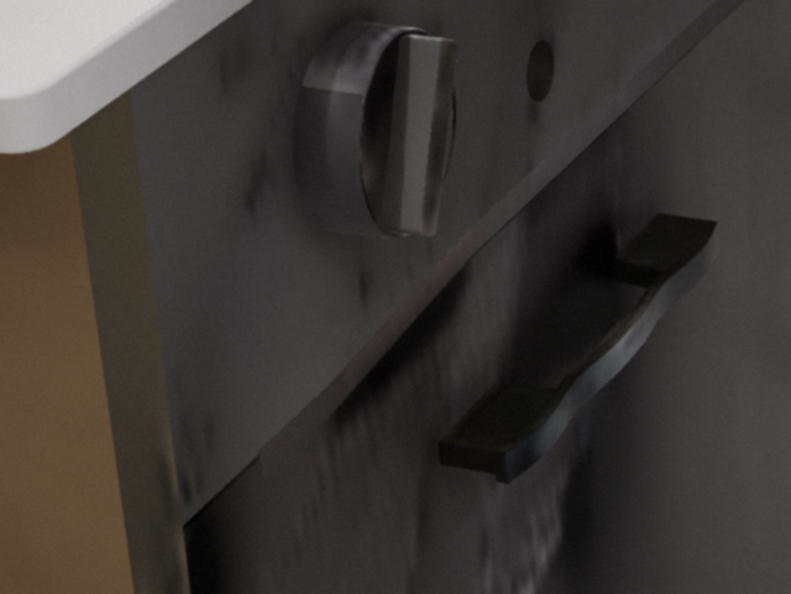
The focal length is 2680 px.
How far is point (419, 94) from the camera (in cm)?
54.2
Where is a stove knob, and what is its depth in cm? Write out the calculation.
Pixel: (370, 163)
Edge pixels: (361, 234), (387, 24)
Span in the image = sqrt((387 - 361)**2 + (234 - 24)**2) = 212 px
Actual span ~ 4.3 cm
Depth = focal length * actual span / span in the image = 2680 * 4.3 / 212 = 54.4 cm
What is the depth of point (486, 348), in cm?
62.8
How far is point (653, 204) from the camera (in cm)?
70.4
